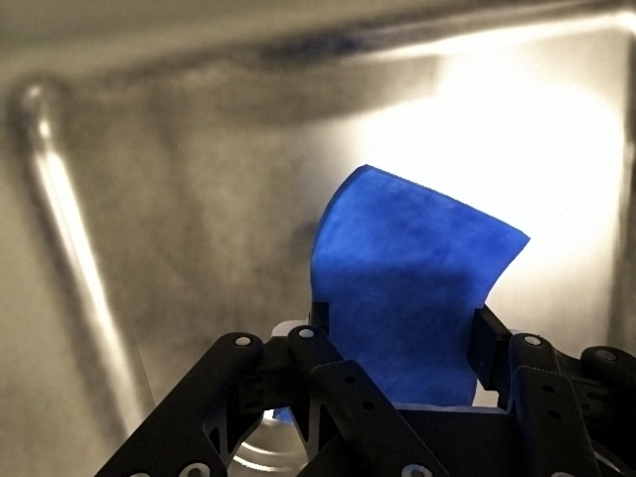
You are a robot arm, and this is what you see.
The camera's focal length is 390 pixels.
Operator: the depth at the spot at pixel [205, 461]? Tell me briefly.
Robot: From the lens, the spot at pixel [205, 461] is about 7.2 centimetres away.
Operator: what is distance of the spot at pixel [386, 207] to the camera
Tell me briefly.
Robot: Relative to the camera, the spot at pixel [386, 207] sits at a depth of 13.2 centimetres.
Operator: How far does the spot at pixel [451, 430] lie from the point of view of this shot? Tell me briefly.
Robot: The z-distance from the camera to the spot at pixel [451, 430] is 8.4 centimetres.
